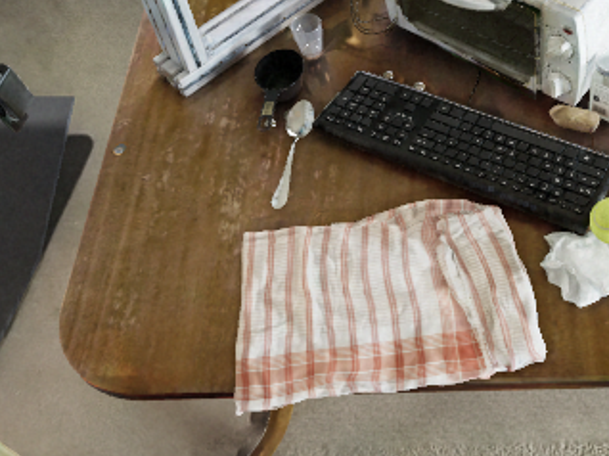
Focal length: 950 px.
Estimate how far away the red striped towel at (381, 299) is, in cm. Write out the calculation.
Actual size ≈ 39.4 cm
Edge pixels: (239, 320), (528, 279)
Size in pixels = √((528 - 239)² + (320 - 279)²) = 292 px
Distance from the camera = focal length · actual size / size in pixels = 950 · 39.4 / 292 = 128.2 cm
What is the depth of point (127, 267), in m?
1.363
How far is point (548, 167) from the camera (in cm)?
138.2
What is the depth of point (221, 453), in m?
2.010
